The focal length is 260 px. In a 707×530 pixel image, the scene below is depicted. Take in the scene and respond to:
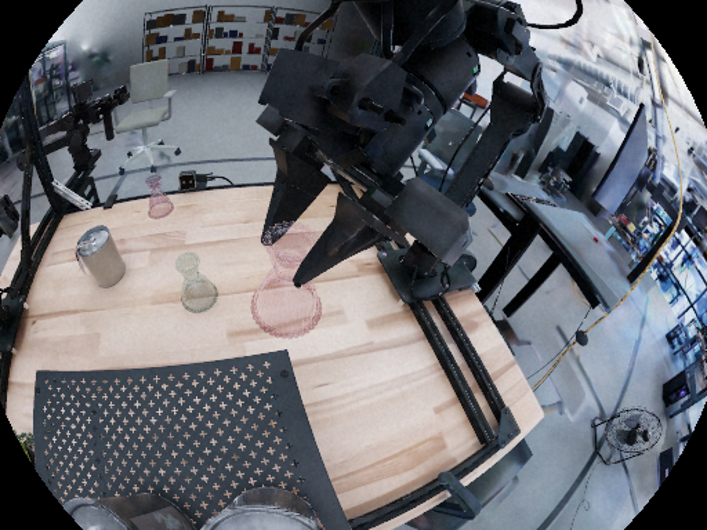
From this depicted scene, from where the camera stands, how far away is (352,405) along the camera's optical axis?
13.51 inches

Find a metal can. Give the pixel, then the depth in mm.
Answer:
(113,271), 333 mm

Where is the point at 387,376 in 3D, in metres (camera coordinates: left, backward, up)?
(-0.054, -0.387, -0.177)

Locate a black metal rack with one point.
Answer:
(314,476)

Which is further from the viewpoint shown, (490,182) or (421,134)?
(490,182)

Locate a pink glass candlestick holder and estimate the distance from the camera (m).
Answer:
(301,313), 0.212 m

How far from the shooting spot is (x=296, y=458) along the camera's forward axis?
17.3 cm

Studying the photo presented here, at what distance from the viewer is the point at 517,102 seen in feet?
0.94

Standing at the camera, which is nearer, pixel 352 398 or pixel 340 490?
pixel 340 490

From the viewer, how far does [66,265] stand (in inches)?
12.61

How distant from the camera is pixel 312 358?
379mm

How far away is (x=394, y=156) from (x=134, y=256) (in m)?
0.54

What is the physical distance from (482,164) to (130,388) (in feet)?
1.72

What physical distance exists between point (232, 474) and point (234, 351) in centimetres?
22.2

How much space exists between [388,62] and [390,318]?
42.6 cm

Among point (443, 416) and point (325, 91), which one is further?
point (443, 416)

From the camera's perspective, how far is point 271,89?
99mm

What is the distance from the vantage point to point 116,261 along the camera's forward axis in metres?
0.34

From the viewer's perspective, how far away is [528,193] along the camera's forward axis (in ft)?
3.32

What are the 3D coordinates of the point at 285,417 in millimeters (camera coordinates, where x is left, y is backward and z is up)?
(60, -196, -133)
